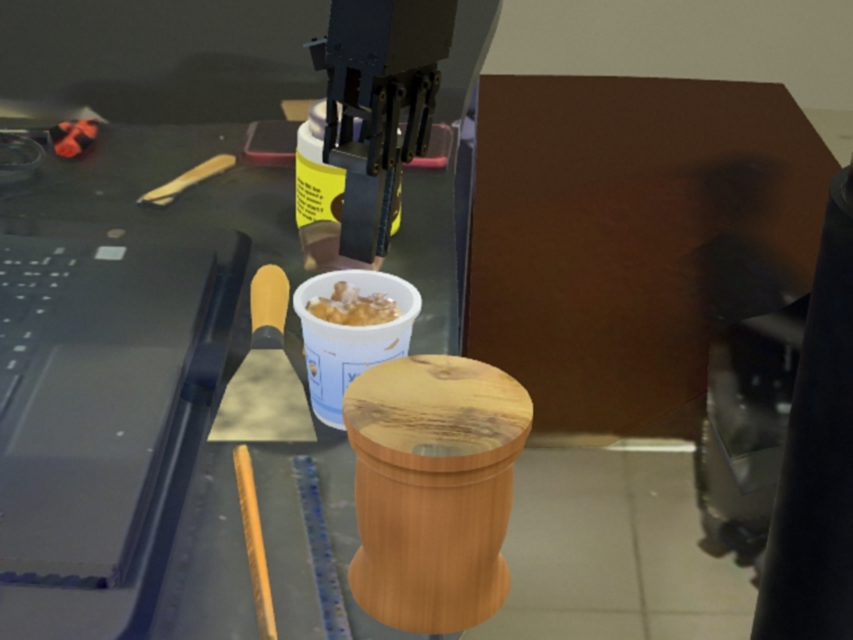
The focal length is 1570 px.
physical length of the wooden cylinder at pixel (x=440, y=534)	0.138 m
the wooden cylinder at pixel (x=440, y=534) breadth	0.077 m
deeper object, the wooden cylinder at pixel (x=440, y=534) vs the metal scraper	the metal scraper
